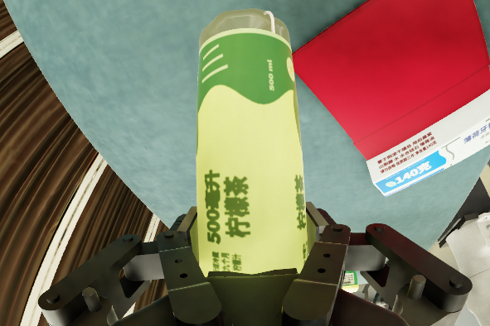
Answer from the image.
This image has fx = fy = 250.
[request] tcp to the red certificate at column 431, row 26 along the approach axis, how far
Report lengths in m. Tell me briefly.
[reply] About 0.07 m along the axis.
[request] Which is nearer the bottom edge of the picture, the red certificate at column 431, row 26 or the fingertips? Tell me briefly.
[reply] The fingertips are closer to the bottom edge than the red certificate at column 431, row 26.
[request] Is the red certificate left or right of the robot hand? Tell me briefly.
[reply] Easy: right.
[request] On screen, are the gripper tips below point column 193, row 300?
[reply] No.
